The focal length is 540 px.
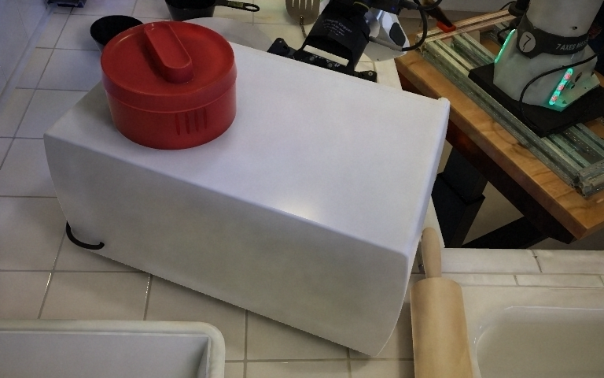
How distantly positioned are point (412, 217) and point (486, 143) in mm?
655

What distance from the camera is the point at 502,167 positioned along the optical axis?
1.032 metres

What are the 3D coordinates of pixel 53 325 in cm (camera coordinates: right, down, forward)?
(-20.3, 11.1, 43.9)

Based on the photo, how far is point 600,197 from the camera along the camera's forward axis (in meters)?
0.957

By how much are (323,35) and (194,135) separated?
262 millimetres

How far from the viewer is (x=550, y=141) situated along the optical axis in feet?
3.252

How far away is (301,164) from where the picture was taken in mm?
493

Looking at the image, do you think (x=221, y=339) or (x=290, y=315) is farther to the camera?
(x=290, y=315)

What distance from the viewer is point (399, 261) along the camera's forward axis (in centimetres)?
44.2

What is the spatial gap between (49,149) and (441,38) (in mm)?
932

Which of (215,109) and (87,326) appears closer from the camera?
(87,326)

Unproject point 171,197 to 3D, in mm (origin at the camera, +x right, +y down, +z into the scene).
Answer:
(-120, 8, 493)

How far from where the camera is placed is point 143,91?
1.486 ft

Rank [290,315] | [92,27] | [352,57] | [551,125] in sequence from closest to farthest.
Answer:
[290,315], [352,57], [92,27], [551,125]

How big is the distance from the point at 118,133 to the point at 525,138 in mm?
796

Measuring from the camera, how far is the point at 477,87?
1.093 metres

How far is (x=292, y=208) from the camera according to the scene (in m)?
0.457
